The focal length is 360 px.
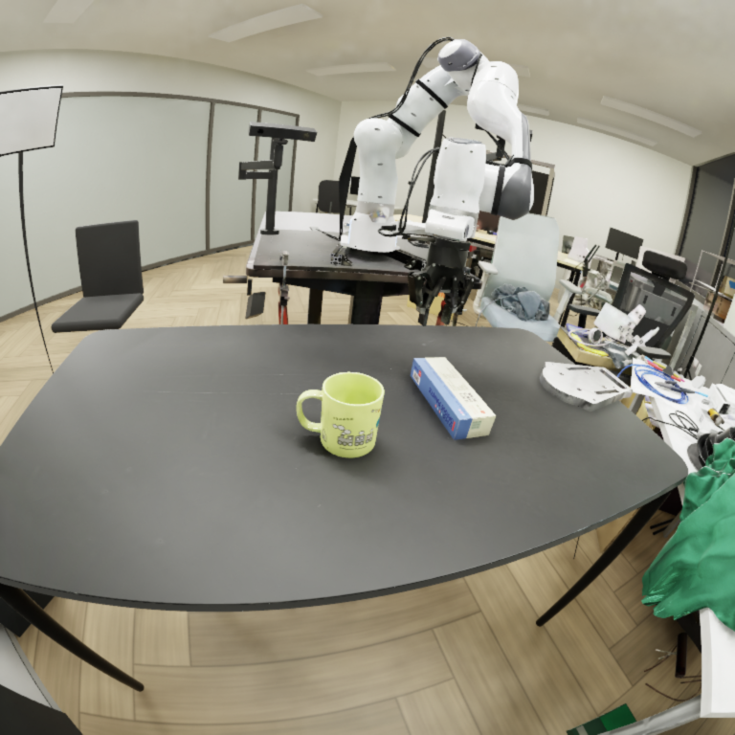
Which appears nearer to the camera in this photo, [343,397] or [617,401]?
[343,397]

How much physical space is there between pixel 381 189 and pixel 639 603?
175.2 cm

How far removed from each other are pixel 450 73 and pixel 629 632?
1.847 metres

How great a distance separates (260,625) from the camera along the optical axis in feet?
2.834

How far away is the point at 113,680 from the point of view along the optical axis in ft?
1.853

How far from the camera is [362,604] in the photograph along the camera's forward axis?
978 mm

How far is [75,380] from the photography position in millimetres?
568

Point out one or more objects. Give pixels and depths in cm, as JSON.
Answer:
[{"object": "yellow green mug", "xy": [347, 426], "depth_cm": 48.1}, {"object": "crumpled clothing", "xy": [523, 299], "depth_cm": 201.1}, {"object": "silver metal mounting plate", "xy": [587, 381], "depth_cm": 77.4}]

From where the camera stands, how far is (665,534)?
1184 millimetres

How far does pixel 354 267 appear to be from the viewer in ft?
3.075

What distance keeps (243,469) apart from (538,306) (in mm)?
1993

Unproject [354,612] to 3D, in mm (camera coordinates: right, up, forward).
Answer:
(-40, -760, 951)

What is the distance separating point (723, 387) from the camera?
84.3 centimetres

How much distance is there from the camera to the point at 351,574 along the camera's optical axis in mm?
349

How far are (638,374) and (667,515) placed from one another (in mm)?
1037

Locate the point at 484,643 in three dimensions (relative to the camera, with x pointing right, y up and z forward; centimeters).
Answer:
(36.6, -86.3, 86.3)

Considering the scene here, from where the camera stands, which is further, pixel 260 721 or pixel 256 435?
pixel 260 721

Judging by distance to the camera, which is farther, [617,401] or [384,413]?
[617,401]
